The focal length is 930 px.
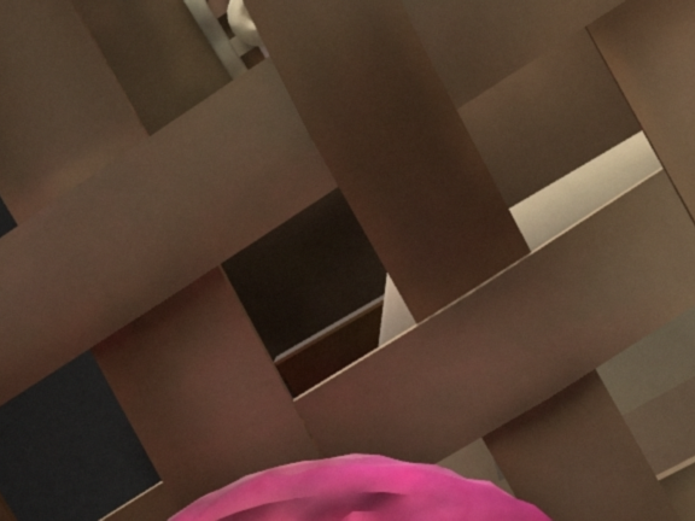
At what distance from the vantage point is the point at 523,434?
0.384 feet

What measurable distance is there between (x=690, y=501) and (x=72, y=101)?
9.1 cm

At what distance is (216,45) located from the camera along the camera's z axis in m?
0.82

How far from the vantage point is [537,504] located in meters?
0.12

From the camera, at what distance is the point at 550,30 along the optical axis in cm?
10.9

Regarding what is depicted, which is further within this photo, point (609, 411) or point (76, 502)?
point (76, 502)

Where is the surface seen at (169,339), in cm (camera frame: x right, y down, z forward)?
(-2.2, 1.0, 11.7)

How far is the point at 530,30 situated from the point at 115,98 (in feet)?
0.17

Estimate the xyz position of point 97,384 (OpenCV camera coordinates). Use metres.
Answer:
(-0.167, 0.083, 0.619)

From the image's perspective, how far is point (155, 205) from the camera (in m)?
0.11

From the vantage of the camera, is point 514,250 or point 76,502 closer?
point 514,250

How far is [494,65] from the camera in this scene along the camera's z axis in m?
0.11

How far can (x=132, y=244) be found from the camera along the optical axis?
0.375 ft

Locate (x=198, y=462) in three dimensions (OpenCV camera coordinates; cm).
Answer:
(-1.9, 2.6, 11.9)

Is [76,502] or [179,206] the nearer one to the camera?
[179,206]

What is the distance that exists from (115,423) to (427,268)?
0.55 meters

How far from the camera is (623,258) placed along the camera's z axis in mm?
113

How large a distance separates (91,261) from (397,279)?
0.125ft

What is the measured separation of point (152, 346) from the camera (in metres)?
0.12

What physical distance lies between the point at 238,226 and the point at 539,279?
0.04 m

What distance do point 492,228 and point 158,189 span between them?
0.135 ft
